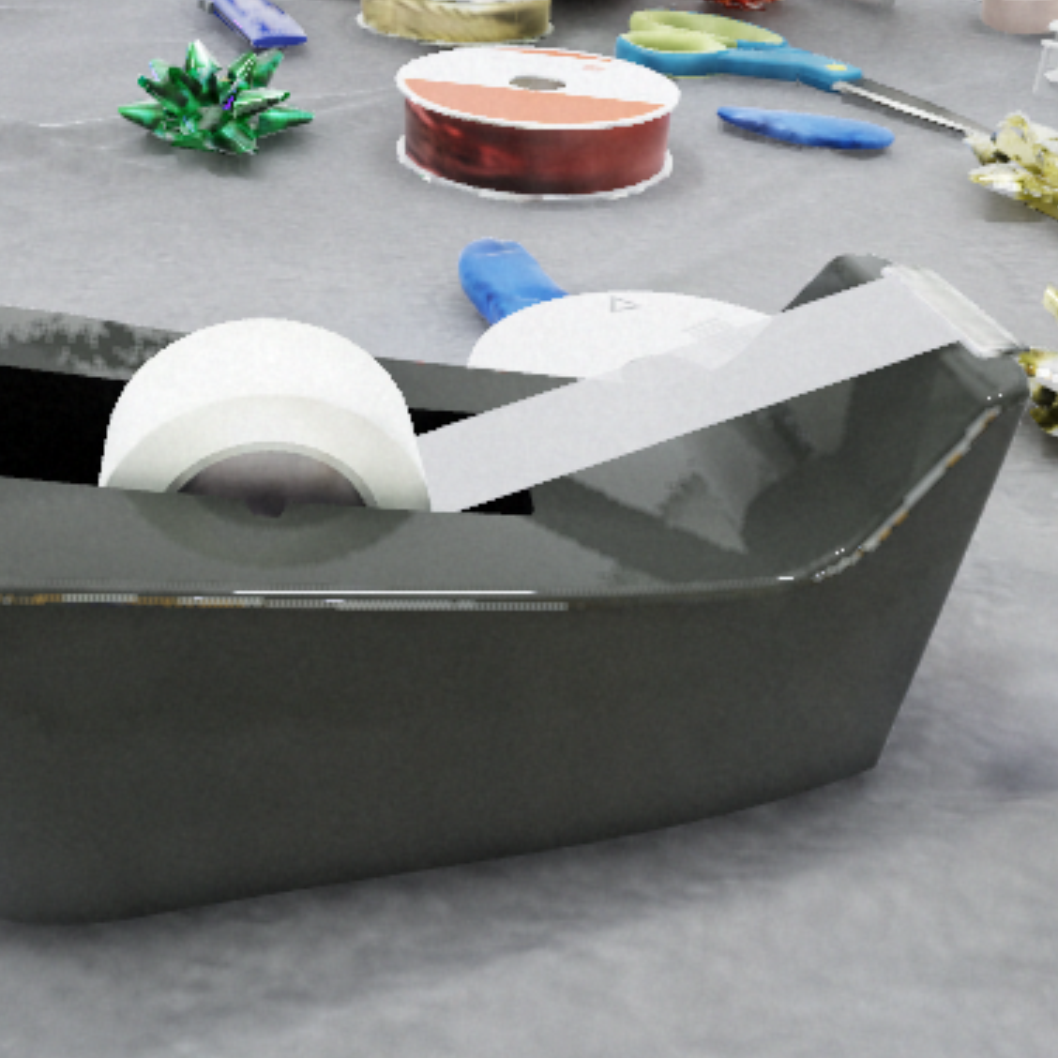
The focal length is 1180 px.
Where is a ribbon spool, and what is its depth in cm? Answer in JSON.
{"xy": [541, 113], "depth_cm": 38.0}
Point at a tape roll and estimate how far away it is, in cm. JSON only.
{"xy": [1039, 7], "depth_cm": 61.9}
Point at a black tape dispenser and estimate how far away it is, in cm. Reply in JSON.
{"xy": [37, 752], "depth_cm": 12.8}
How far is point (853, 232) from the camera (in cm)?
37.2
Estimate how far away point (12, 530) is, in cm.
12.2
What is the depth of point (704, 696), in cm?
15.0
